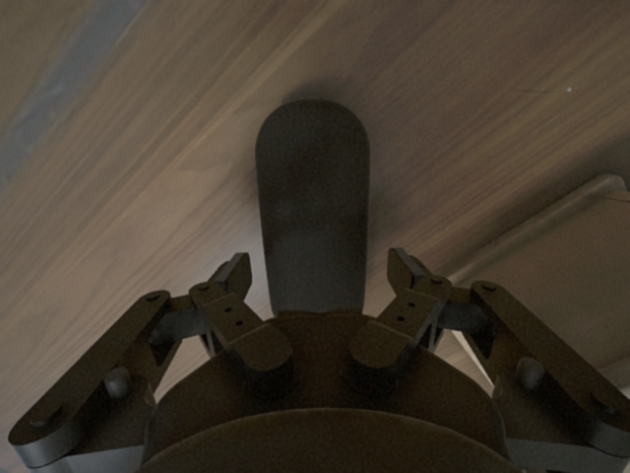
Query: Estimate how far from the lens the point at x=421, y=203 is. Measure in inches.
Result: 7.0
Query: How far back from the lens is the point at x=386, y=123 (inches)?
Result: 6.3
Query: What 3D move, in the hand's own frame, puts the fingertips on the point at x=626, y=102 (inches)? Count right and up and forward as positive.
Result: (+7.7, +3.7, +1.3)
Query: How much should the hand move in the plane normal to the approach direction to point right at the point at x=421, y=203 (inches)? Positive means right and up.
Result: (+3.0, +1.2)
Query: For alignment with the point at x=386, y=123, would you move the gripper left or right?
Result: right
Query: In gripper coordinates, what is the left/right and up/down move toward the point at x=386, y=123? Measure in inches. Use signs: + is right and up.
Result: (+1.8, +3.3)
